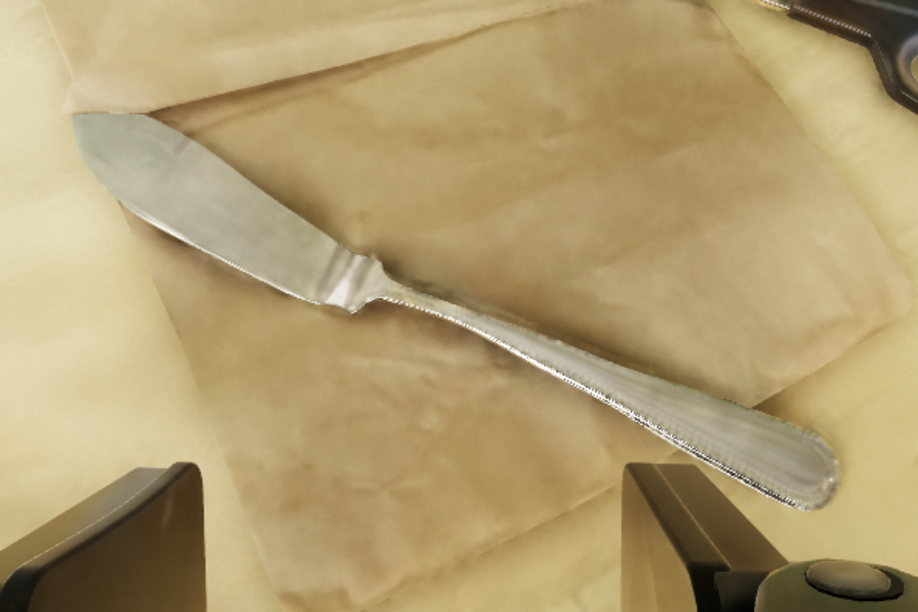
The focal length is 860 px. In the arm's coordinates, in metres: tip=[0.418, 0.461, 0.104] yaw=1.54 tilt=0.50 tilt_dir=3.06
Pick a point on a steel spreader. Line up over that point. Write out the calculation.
Steel spreader: pixel (778, 464)
Where the gripper would land: (437, 609)
Error right in the picture ≈ 0.074 m
Error up in the picture ≈ 0.030 m
Picture right, in the arm's axes = (cos(yaw), sin(yaw)) = (cos(1.54), sin(1.54)) = (0.031, 1.000)
Picture up, in the arm's axes = (-sin(yaw), cos(yaw)) = (-1.000, 0.031)
Move = error right × picture right + error up × picture up = 0.074 × (0.031, 1.000) + 0.030 × (-1.000, 0.031) = (-0.028, 0.075) m
Target = tip + move = (0.418, 0.461) + (-0.028, 0.075) = (0.390, 0.536) m
Distance to move = √((-0.028)² + 0.075²) = 0.080 m
Lined up before the move (within 0.02 m)? 0.080 ≥ 0.02, so no
